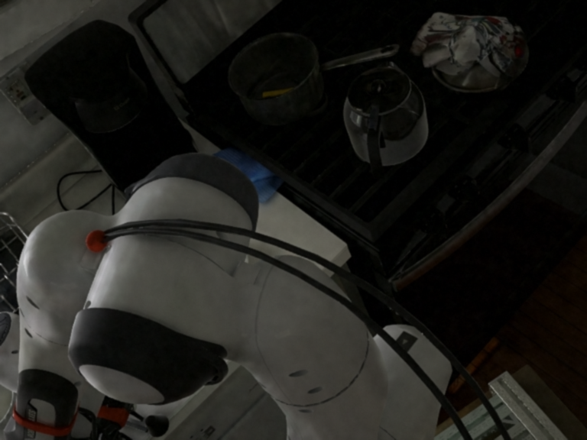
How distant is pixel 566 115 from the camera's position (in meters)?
1.468

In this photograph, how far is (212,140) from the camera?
1.526 m

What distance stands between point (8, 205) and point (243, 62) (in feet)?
1.965

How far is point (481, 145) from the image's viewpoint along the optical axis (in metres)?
1.251

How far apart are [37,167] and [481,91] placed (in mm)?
941

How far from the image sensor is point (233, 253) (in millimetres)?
541

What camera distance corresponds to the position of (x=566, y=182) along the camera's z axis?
1687 mm

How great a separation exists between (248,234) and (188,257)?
0.242 ft

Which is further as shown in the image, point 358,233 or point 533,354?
point 533,354

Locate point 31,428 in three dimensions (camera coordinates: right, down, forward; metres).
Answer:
(-0.283, 0.225, 0.721)

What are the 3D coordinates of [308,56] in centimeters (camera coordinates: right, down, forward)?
(3.2, -34.6, 141.1)

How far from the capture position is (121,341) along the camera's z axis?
1.544 ft

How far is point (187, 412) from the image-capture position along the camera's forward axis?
1.138 m

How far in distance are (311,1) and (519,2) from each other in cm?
46.7

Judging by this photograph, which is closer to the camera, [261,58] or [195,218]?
[195,218]

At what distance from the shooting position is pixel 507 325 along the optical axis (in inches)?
78.04

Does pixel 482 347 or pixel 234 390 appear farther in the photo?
pixel 482 347
